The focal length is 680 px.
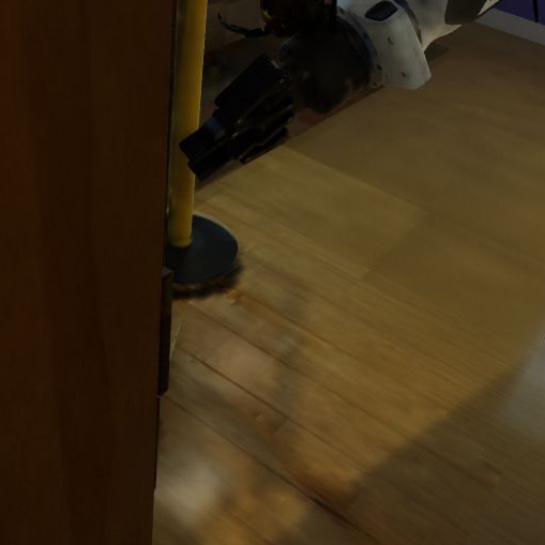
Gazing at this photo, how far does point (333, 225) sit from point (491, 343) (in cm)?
63.2

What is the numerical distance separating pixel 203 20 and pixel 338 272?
80.5 centimetres

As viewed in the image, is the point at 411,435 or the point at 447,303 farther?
the point at 447,303

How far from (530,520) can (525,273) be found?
0.91 meters

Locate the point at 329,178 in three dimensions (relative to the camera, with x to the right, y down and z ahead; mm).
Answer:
(203, -337, 2417)

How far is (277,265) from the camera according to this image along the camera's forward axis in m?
1.98

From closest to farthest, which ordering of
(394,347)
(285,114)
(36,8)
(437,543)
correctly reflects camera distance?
1. (36,8)
2. (285,114)
3. (437,543)
4. (394,347)

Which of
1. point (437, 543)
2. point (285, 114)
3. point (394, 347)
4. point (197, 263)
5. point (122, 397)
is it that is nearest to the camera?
point (285, 114)

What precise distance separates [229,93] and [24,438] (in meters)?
0.33

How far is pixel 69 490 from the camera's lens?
652mm

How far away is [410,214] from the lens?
229.6cm

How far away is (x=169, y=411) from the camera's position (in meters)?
1.50

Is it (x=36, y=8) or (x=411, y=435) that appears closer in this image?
(x=36, y=8)

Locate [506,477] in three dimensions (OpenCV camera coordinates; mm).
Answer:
(516, 450, 1486)

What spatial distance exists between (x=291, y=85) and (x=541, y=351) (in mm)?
1490

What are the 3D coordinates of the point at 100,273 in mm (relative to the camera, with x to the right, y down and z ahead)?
(-137, 1, 536)

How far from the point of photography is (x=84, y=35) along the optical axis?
1.360 feet

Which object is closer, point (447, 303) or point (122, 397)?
point (122, 397)

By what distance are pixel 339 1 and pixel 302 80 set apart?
78 mm

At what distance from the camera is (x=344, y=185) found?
2.39 m

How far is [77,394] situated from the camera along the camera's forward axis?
58.8 cm

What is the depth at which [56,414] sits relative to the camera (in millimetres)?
576

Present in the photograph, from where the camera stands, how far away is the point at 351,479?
56.23 inches
